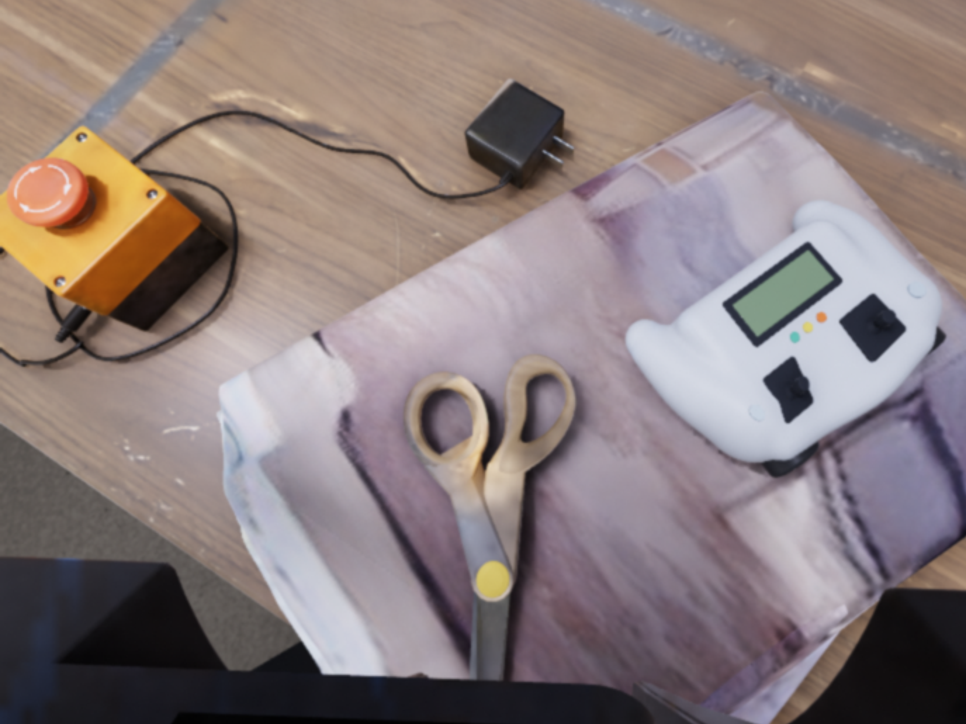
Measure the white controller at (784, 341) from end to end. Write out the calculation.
Actual span ≈ 14.4 cm
Edges: (684, 420), (899, 252)
Span in the image = sqrt((899 - 684)^2 + (420 - 252)^2) = 273 px
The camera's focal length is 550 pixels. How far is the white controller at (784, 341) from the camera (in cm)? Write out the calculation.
Distance from the camera = focal length * actual span / span in the image = 550 * 14.4 / 273 = 29.0 cm
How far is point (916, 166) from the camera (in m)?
0.377
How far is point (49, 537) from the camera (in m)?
1.140
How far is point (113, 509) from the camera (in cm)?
115.5
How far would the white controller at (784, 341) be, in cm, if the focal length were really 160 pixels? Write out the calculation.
Distance from the camera = focal length * actual span / span in the image = 160 * 14.4 / 273 = 8.4 cm
